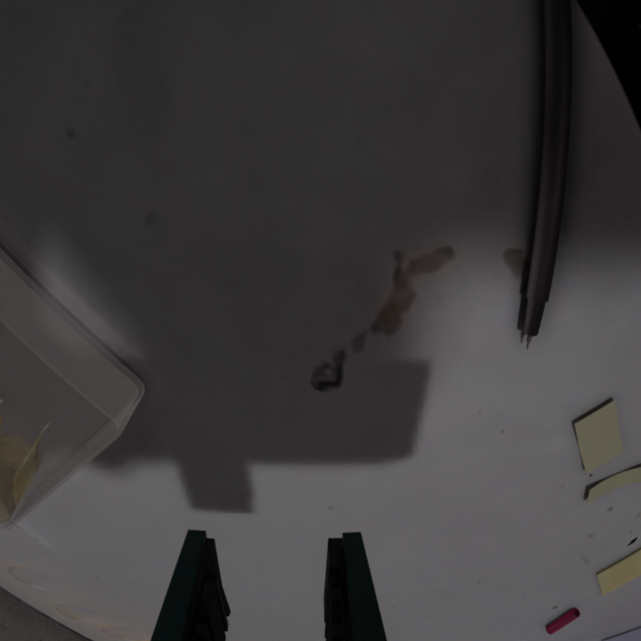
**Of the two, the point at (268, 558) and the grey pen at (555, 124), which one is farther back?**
point at (268, 558)

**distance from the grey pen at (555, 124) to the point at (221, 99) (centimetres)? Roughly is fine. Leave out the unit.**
10

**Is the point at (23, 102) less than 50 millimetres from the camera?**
no

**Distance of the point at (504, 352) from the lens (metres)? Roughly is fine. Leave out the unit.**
0.16

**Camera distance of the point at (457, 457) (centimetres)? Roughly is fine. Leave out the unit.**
18

